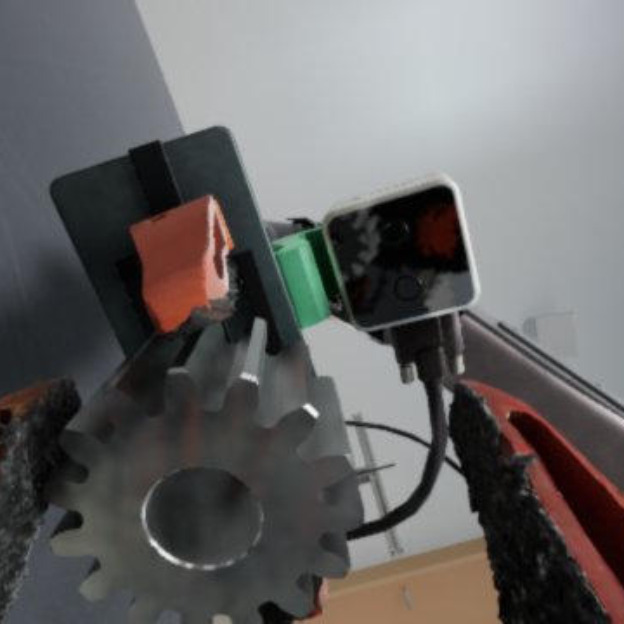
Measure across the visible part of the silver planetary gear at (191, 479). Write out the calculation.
Actual size ≈ 4.0 cm
Edges: (43, 500), (353, 457)
Size in the image = √((353 - 43)² + (500 - 457)²) = 313 px
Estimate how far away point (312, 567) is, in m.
0.066
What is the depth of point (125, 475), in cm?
6.2
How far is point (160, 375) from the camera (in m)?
0.069
